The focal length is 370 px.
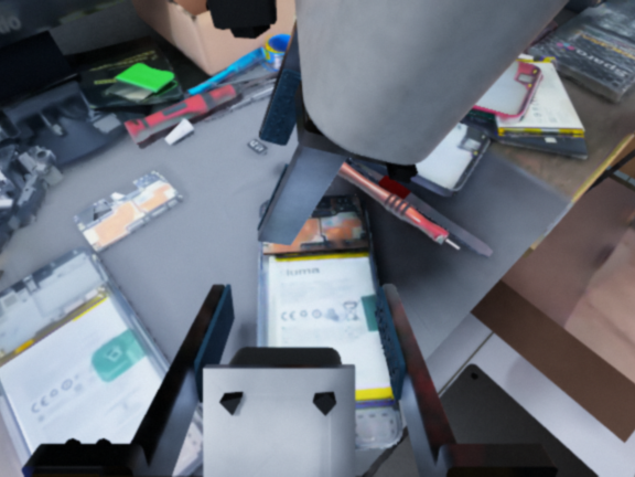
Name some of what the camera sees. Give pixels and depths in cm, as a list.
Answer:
- phone motherboard [151, 190]: 26.8 cm
- dark grey package [603, 63]: 33.5 cm

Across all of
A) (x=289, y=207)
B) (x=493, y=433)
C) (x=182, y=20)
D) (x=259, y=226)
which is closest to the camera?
(x=289, y=207)

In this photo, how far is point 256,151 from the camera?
28.9 cm

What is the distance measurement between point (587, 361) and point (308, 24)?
1.135 meters

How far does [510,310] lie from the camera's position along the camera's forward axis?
101.7 cm

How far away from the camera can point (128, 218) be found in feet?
0.836

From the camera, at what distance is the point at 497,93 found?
1.027 ft

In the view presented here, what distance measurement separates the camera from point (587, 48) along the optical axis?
1.142 feet

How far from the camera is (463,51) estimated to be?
0.262ft

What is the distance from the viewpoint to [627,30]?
364 mm

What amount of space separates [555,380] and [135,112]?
42.49 inches

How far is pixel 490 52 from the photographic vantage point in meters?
0.080

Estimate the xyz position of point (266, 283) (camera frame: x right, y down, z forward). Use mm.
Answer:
(-31, 27, 226)

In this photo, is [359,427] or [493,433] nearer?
[359,427]

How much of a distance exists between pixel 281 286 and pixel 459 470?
0.145 m

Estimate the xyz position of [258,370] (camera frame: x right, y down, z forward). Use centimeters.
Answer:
(-1.0, 2.3, 6.6)

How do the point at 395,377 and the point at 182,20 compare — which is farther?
the point at 182,20

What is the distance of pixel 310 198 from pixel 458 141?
0.175 meters
